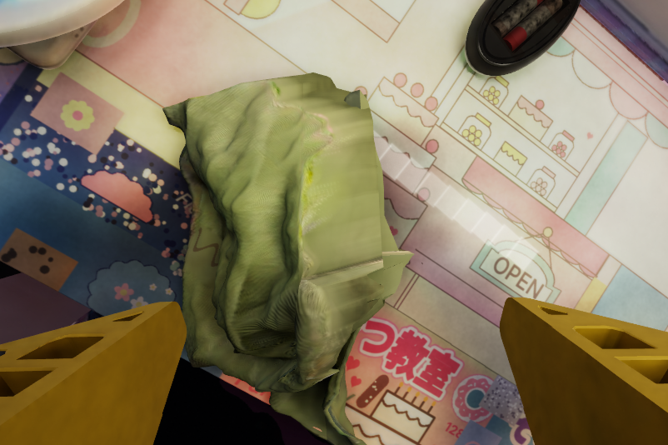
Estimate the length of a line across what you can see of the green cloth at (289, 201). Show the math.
Physical size ≈ 21.8 cm
Edge pixels: (278, 77), (311, 432)
Size in pixels = √((311 − 278)² + (432 − 77)²) = 357 px
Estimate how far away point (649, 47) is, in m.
0.214
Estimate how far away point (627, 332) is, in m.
0.069
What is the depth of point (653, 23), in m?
0.200
